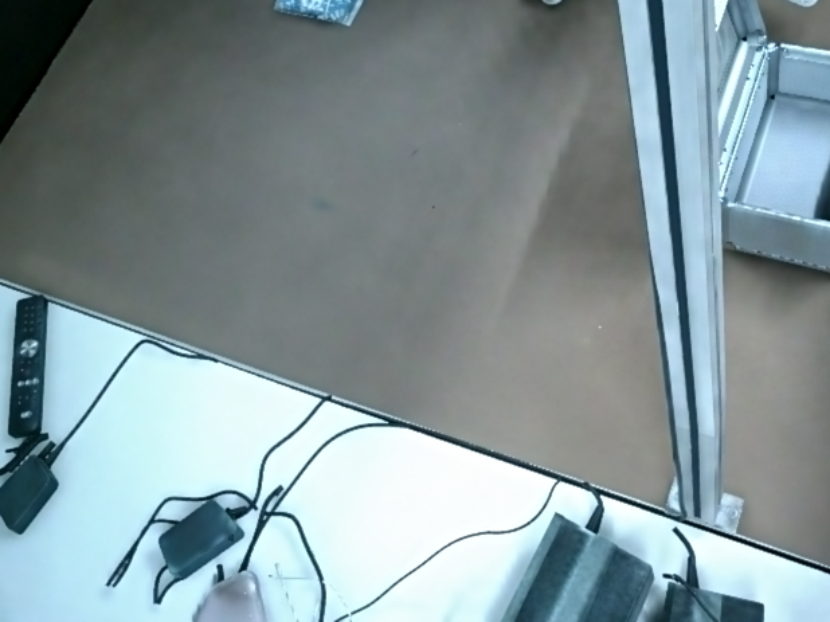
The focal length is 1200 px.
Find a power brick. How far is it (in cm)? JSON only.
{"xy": [195, 534], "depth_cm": 149.5}
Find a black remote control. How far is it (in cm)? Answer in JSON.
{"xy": [20, 399], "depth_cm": 167.6}
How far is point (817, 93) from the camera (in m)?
1.601
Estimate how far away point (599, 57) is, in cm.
175.6
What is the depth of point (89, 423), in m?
1.651
